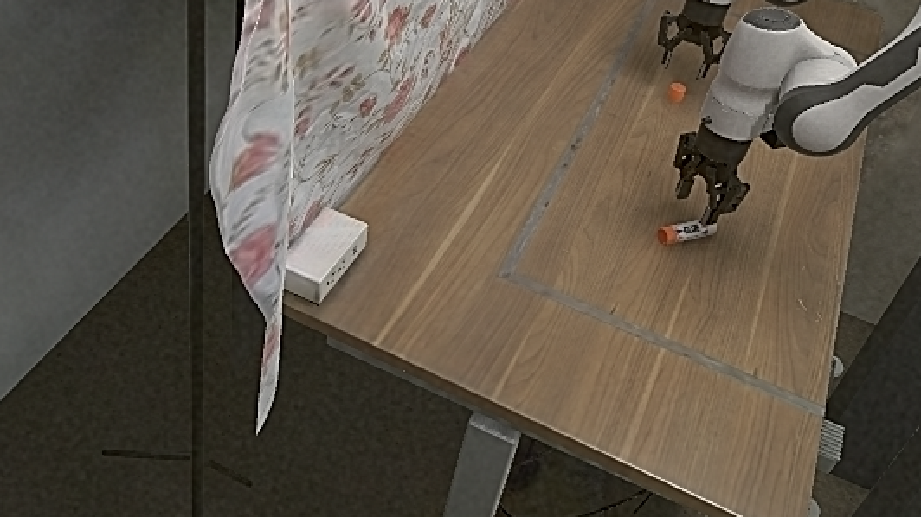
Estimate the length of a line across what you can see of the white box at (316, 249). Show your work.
Physical span ≈ 8.0 cm
Endpoints: (299, 236), (344, 271)
Apparent span = √((344 − 299)² + (271 − 236)²) = 57 px
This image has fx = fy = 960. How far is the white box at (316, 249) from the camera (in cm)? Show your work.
Depth = focal length × physical span / apparent span = 960 × 8.0 / 57 = 134.7 cm
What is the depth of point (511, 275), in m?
1.408
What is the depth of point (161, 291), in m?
2.449
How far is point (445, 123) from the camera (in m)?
1.683
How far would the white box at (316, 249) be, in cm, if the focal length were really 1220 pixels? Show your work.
Depth = focal length × physical span / apparent span = 1220 × 8.0 / 57 = 171.2 cm
